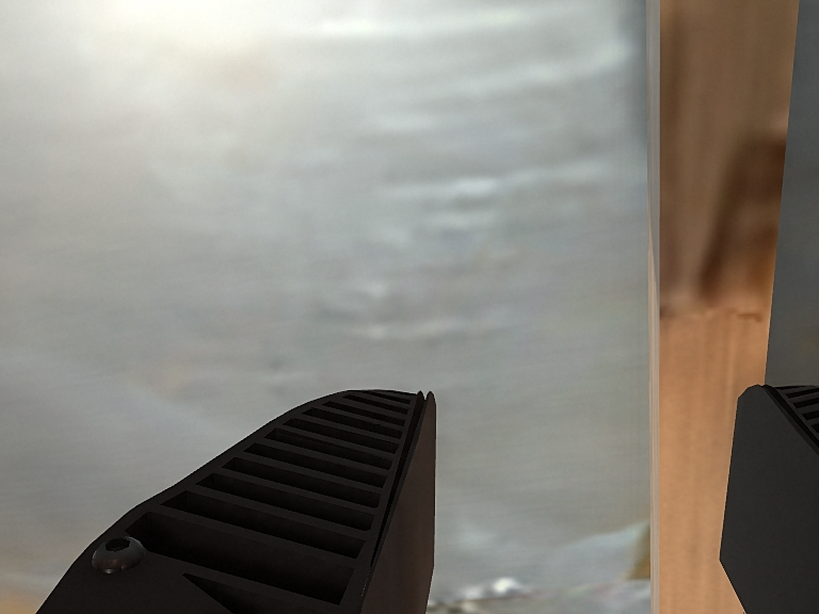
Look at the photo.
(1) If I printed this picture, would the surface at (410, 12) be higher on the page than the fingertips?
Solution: Yes.
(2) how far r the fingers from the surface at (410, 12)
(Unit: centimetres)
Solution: Roughly 9.1 centimetres.
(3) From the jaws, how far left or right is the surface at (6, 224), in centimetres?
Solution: Left 11.8 centimetres.
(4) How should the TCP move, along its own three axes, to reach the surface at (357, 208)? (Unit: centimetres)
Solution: Left 3.9 centimetres / up 1.4 centimetres / forward 8.5 centimetres.
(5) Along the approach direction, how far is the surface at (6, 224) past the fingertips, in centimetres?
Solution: Roughly 9.6 centimetres.
